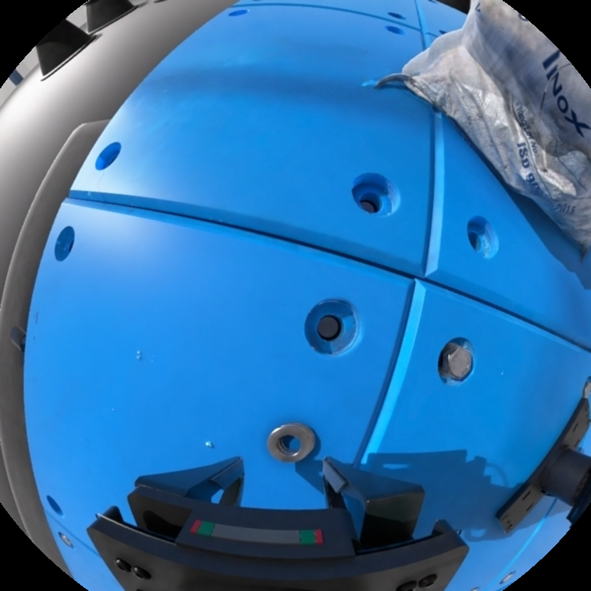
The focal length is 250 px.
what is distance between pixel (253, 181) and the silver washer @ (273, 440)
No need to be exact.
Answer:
Approx. 20 centimeters
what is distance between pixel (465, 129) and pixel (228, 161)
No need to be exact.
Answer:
Approx. 24 centimeters
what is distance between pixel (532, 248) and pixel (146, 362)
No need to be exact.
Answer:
Approx. 38 centimeters
